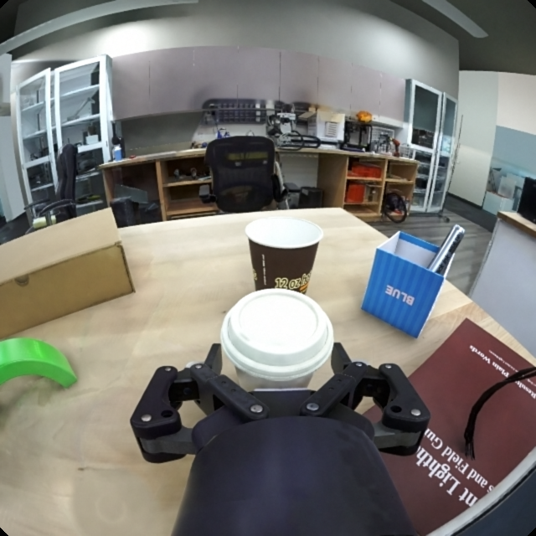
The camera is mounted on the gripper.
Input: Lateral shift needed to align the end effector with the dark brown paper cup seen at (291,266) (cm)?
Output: right by 1.8
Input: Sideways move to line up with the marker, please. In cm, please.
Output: right by 22.1
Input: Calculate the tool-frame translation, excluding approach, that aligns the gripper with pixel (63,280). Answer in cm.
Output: left by 29.0, up by 4.0
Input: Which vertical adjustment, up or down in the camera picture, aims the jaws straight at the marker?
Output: up
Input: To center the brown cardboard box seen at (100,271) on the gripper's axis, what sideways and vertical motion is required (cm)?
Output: left by 24.3, up by 4.8
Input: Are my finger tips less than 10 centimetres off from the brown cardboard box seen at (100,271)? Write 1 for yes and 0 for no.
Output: 0
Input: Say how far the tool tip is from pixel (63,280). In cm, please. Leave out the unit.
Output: 30.3
